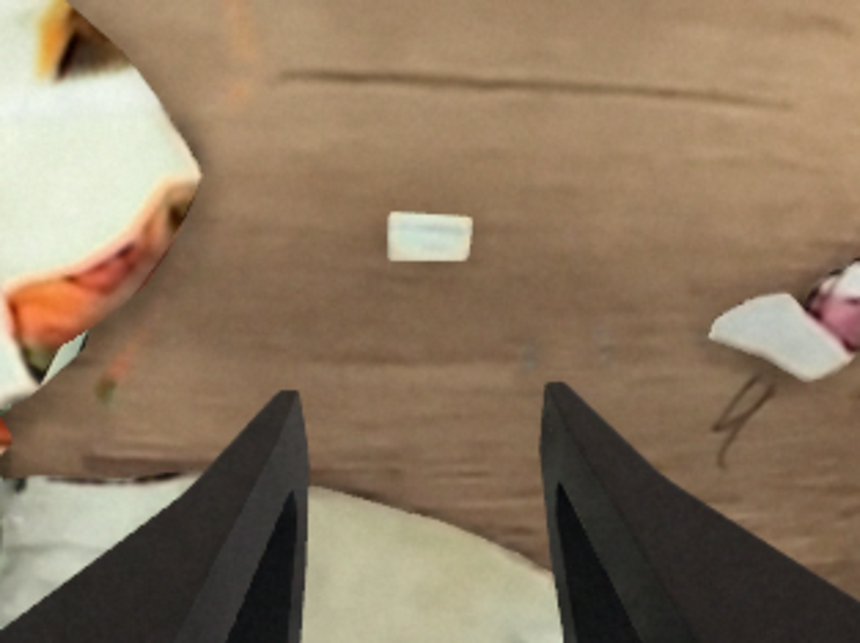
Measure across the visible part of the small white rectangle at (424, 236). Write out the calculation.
Physical size ≈ 1.6 cm
Opposite edges: (387, 236), (469, 236)
Size in pixels = 469 - 387 = 82 px
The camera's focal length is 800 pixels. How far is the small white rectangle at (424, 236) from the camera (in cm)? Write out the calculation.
Depth = focal length * physical size / size in pixels = 800 * 1.6 / 82 = 15.6 cm
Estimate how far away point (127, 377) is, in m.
0.173
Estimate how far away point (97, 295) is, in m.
0.143
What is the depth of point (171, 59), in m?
0.133
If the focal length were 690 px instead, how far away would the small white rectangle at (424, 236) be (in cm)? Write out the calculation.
Depth = focal length * physical size / size in pixels = 690 * 1.6 / 82 = 13.5 cm
